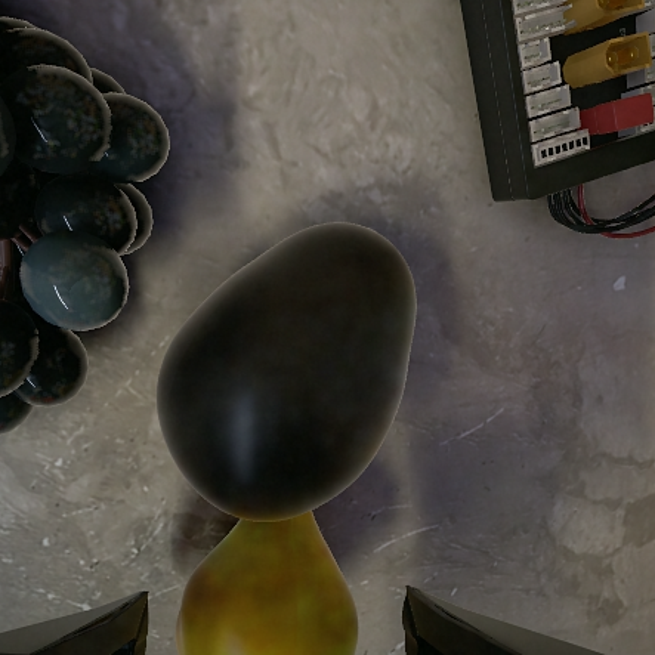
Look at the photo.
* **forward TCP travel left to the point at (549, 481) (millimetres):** 43
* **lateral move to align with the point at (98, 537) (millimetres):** 58 left
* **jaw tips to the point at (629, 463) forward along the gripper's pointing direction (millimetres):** 50
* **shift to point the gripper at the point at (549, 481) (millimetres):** 108 right, 26 up
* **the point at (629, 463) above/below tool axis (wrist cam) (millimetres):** 31 up
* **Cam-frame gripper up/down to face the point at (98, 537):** up
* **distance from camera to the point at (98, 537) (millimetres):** 162
